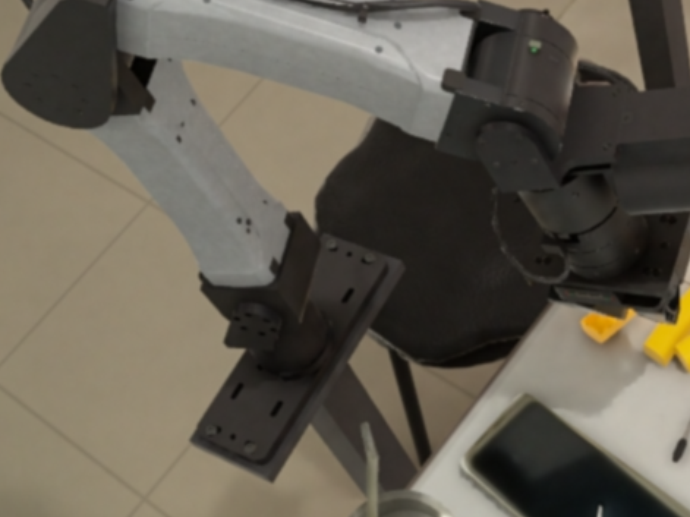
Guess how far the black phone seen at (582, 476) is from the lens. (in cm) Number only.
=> 92.3
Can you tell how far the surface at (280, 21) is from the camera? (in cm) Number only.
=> 68.2
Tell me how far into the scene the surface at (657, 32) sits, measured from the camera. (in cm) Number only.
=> 147.3
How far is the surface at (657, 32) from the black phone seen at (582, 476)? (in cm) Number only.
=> 71.1
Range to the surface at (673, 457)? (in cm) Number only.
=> 91.4
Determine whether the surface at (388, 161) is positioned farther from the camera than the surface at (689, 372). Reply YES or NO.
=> YES.
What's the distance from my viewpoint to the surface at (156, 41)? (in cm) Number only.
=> 70.2
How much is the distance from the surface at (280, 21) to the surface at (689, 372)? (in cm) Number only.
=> 44.3
